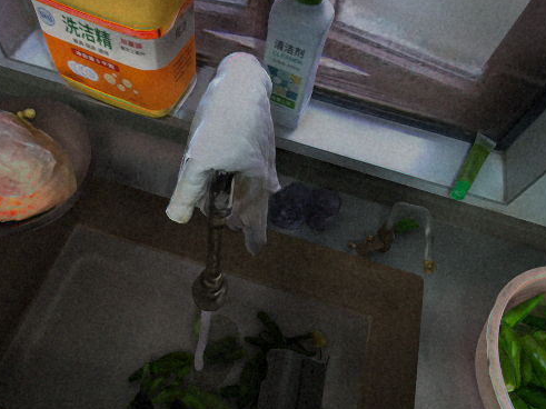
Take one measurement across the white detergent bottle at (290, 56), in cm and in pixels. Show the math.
Actual size ~ 7.9 cm
Edges: (264, 49), (317, 64)
Apparent size = sqrt((317 - 264)**2 + (64 - 49)**2) = 55 px
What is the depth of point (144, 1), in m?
0.516
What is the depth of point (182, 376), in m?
0.730
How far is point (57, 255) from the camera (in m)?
0.833
